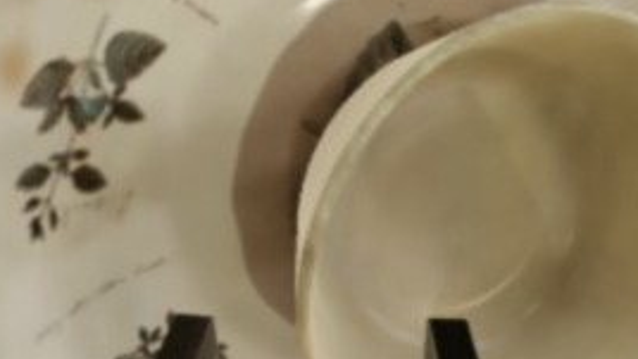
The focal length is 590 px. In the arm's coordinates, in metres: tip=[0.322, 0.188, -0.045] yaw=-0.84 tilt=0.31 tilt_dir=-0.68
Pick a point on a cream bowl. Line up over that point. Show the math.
Cream bowl: at (574, 136)
Spot straight below the gripper: (299, 301)
Gap right in the picture ≈ 0.114 m
Gap up in the picture ≈ 0.018 m
Picture right, in the arm's axes = (cos(yaw), sin(yaw)) = (cos(-0.84), sin(-0.84)) = (0.667, -0.745)
Picture up, in the arm's axes = (-sin(yaw), cos(yaw)) = (0.745, 0.667)
Move = gap right × picture right + gap up × picture up = 0.114 × (0.667, -0.745) + 0.018 × (0.745, 0.667) = (0.089, -0.073) m
Goal = tip + move = (0.322, 0.188) + (0.089, -0.073) = (0.411, 0.115) m
Distance to move = √(0.089² + (-0.073)²) = 0.115 m
Lined up before moving (within 0.02 m)? 0.115 ≥ 0.02, so no
